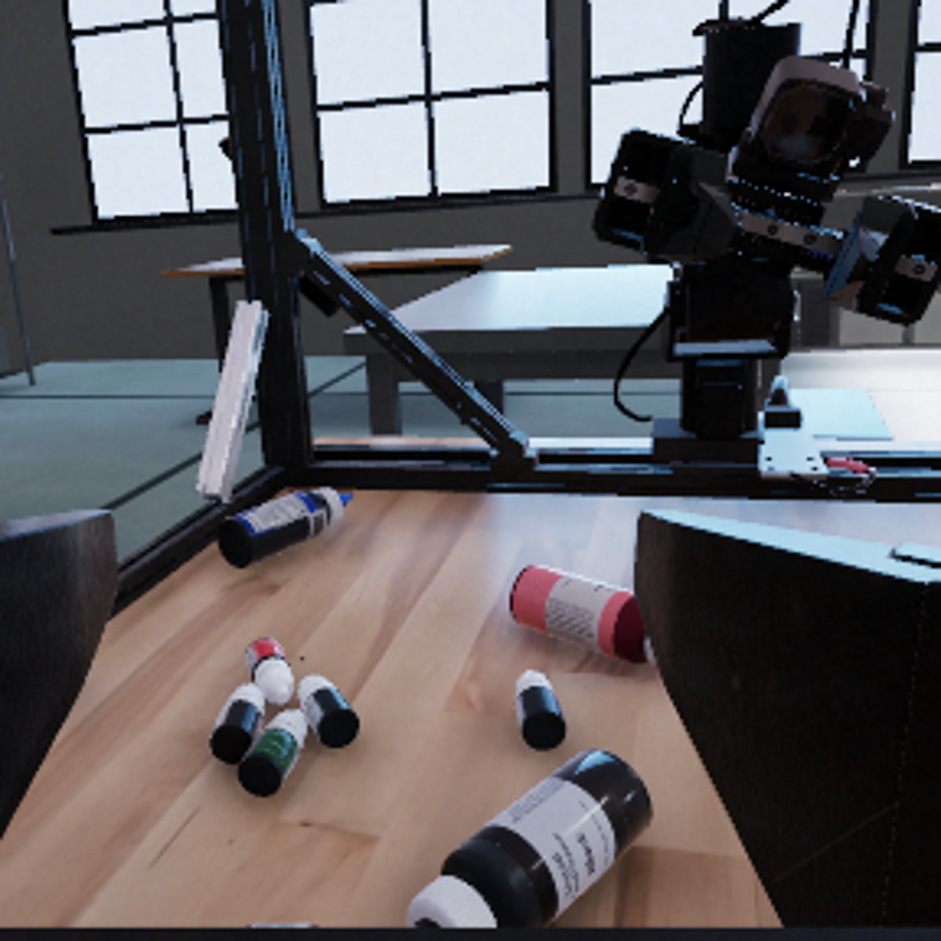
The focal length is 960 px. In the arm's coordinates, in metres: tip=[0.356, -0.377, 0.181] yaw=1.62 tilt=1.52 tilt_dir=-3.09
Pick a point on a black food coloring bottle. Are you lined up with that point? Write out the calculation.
Black food coloring bottle: pixel (579, 821)
Going straight down, the gripper lands: below the image
Error right in the image ~ 0.053 m
Error up in the image ~ 0.170 m
Image right, in the arm's axes = (cos(yaw), sin(yaw)) = (cos(1.62), sin(1.62)) = (-0.049, 0.999)
Image up, in the arm's axes = (-sin(yaw), cos(yaw)) = (-0.999, -0.049)
Move = error right * image right + error up * image up = 0.053 * (-0.049, 0.999) + 0.170 * (-0.999, -0.049) = (-0.172, 0.045) m
New position = tip + move = (0.356, -0.377) + (-0.172, 0.045) = (0.184, -0.332) m
Length of the move = sqrt((-0.172)**2 + 0.045**2) = 0.178 m
Lined up (within 0.02 m)? 0.178 >= 0.02, so no
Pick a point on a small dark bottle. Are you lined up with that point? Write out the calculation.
Small dark bottle: pixel (328, 707)
Going straight down, the gripper lands: below the image
Error right in the image ~ -0.038 m
Error up in the image ~ 0.275 m
Image right, in the arm's axes = (cos(yaw), sin(yaw)) = (cos(1.62), sin(1.62)) = (-0.049, 0.999)
Image up, in the arm's axes = (-sin(yaw), cos(yaw)) = (-0.999, -0.049)
Move = error right * image right + error up * image up = -0.038 * (-0.049, 0.999) + 0.275 * (-0.999, -0.049) = (-0.273, -0.051) m
New position = tip + move = (0.356, -0.377) + (-0.273, -0.051) = (0.083, -0.428) m
Length of the move = sqrt((-0.273)**2 + (-0.051)**2) = 0.278 m
Lined up (within 0.02 m)? 0.278 >= 0.02, so no
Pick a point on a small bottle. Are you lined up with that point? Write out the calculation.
Small bottle: pixel (547, 726)
Going straight down, the gripper lands: below the image
Error right in the image ~ 0.057 m
Error up in the image ~ 0.261 m
Image right, in the arm's axes = (cos(yaw), sin(yaw)) = (cos(1.62), sin(1.62)) = (-0.049, 0.999)
Image up, in the arm's axes = (-sin(yaw), cos(yaw)) = (-0.999, -0.049)
Move = error right * image right + error up * image up = 0.057 * (-0.049, 0.999) + 0.261 * (-0.999, -0.049) = (-0.264, 0.044) m
New position = tip + move = (0.356, -0.377) + (-0.264, 0.044) = (0.092, -0.333) m
Length of the move = sqrt((-0.264)**2 + 0.044**2) = 0.268 m
Lined up (within 0.02 m)? 0.268 >= 0.02, so no
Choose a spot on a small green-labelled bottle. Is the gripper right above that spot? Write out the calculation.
Small green-labelled bottle: pixel (282, 749)
Going straight down, the gripper lands: below the image
Error right in the image ~ -0.055 m
Error up in the image ~ 0.247 m
Image right, in the arm's axes = (cos(yaw), sin(yaw)) = (cos(1.62), sin(1.62)) = (-0.049, 0.999)
Image up, in the arm's axes = (-sin(yaw), cos(yaw)) = (-0.999, -0.049)
Move = error right * image right + error up * image up = -0.055 * (-0.049, 0.999) + 0.247 * (-0.999, -0.049) = (-0.244, -0.067) m
New position = tip + move = (0.356, -0.377) + (-0.244, -0.067) = (0.112, -0.444) m
Length of the move = sqrt((-0.244)**2 + (-0.067)**2) = 0.253 m
Lined up (within 0.02 m)? 0.253 >= 0.02, so no
